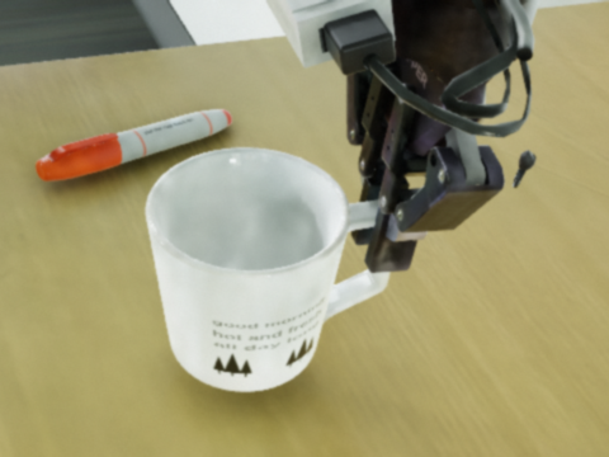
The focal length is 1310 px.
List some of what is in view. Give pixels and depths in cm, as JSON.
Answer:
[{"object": "white cup", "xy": [226, 240], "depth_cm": 67.0}, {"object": "marker", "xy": [185, 127], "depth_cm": 82.6}]

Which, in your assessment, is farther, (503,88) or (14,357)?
(503,88)

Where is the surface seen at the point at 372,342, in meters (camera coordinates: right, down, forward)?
(0.037, 0.061, 0.709)

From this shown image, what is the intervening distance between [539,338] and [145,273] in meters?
0.221

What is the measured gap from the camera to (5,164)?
797 millimetres

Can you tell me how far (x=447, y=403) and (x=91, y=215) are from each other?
0.238 metres

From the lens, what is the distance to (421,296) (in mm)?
744

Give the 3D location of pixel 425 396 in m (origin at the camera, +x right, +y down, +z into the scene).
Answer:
(0.063, 0.087, 0.681)

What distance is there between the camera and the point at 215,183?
649 millimetres

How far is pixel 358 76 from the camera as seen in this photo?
25.30 inches

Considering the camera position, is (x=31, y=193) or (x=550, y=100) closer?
(x=31, y=193)

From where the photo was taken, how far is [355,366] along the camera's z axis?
2.273ft

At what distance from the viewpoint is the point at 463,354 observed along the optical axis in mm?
710

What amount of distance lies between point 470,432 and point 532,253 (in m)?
0.160

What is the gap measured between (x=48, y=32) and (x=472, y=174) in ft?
6.212

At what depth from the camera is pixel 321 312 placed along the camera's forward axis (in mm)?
628

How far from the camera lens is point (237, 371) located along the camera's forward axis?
2.056 feet

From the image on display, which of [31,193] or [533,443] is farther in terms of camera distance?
[31,193]
